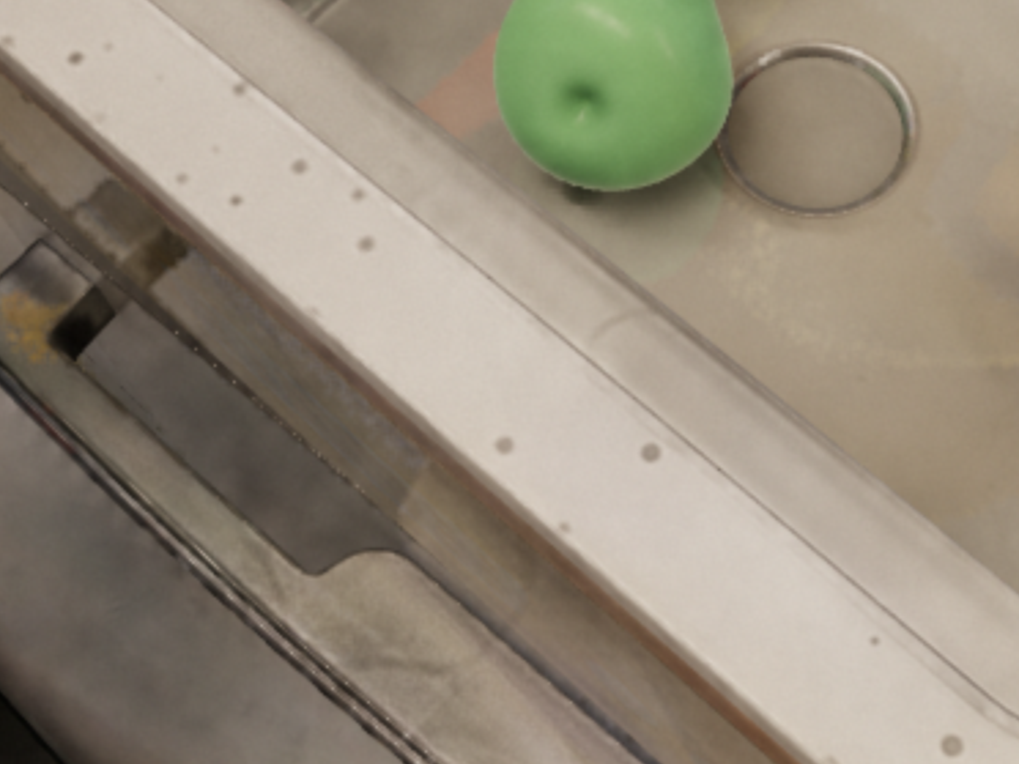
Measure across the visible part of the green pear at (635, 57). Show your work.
Actual size ≈ 4.6 cm
Edges: (496, 100), (722, 32)
Size in pixels = √((722 − 496)² + (100 − 32)²) = 236 px
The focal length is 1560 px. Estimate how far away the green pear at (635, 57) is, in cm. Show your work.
Depth = focal length × actual size / size in pixels = 1560 × 4.6 / 236 = 30.4 cm
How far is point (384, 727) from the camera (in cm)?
36.3
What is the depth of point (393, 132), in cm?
25.8
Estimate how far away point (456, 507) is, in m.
0.271
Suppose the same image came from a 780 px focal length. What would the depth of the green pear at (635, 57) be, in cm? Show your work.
Depth = focal length × actual size / size in pixels = 780 × 4.6 / 236 = 15.2 cm
